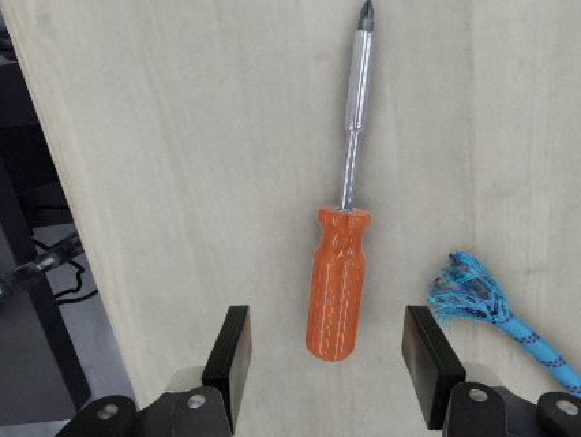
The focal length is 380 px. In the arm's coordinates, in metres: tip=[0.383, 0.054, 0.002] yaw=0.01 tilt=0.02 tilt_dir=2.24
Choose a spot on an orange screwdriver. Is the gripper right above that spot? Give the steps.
Orange screwdriver: pixel (328, 314)
Spot straight below the gripper: (323, 255)
Offset right in the picture ≈ 0.003 m
Offset up in the picture ≈ -0.031 m
Picture right, in the arm's axes = (cos(yaw), sin(yaw)) = (cos(0.01), sin(0.01)) = (1.000, 0.010)
Picture up, in the arm's axes = (-sin(yaw), cos(yaw)) = (-0.010, 1.000)
Move = offset right × picture right + offset up × picture up = 0.003 × (1.000, 0.010) + (-0.031) × (-0.010, 1.000) = (0.003, -0.031) m
New position = tip + move = (0.383, 0.054) + (0.003, -0.031) = (0.386, 0.023) m
Length of the move = √(0.003² + (-0.031)²) = 0.031 m
Lined up (within 0.02 m)? 0.031 ≥ 0.02, so no
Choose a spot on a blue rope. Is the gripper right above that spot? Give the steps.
Blue rope: pixel (491, 309)
Spot straight below the gripper: (323, 255)
Offset right in the picture ≈ 0.098 m
Offset up in the picture ≈ -0.035 m
Picture right, in the arm's axes = (cos(yaw), sin(yaw)) = (cos(0.01), sin(0.01)) = (1.000, 0.010)
Picture up, in the arm's axes = (-sin(yaw), cos(yaw)) = (-0.010, 1.000)
Move = offset right × picture right + offset up × picture up = 0.098 × (1.000, 0.010) + (-0.035) × (-0.010, 1.000) = (0.098, -0.034) m
New position = tip + move = (0.383, 0.054) + (0.098, -0.034) = (0.481, 0.020) m
Length of the move = √(0.098² + (-0.034)²) = 0.104 m
Lined up (within 0.02 m)? 0.104 ≥ 0.02, so no
